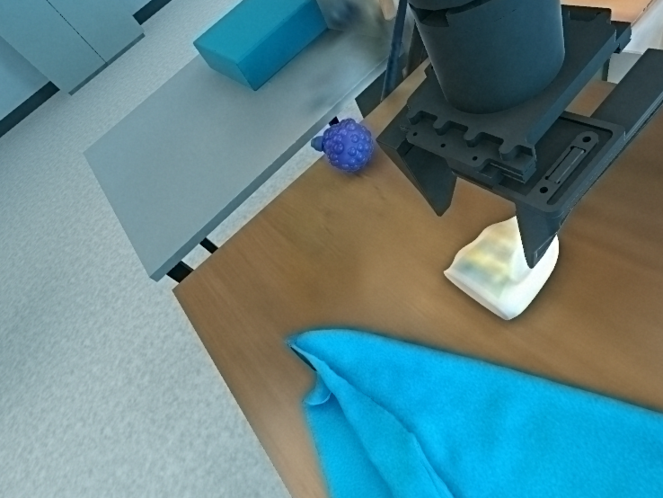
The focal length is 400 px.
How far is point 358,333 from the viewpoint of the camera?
0.316m

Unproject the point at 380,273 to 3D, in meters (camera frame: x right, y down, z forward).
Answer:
(0.044, 0.022, 0.356)

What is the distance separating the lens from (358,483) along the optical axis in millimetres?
269

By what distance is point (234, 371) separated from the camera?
366 mm

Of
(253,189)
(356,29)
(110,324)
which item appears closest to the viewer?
(253,189)

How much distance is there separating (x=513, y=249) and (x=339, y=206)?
18.9 cm

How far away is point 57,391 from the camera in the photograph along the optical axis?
5.231 ft

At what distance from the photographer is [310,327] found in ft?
1.170

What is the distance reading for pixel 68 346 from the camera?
1.719 meters

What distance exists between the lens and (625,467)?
0.703 ft

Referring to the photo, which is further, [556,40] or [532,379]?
[532,379]

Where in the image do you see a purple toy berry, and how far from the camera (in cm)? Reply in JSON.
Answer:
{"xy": [357, 142], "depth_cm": 41.0}

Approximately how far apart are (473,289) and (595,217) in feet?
0.371

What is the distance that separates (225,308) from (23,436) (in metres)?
1.664

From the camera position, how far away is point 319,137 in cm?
42.5

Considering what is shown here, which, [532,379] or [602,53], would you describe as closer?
[602,53]

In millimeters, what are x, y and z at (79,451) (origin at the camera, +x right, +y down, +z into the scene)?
(-851, 686, 1383)

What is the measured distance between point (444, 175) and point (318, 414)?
20.1 centimetres
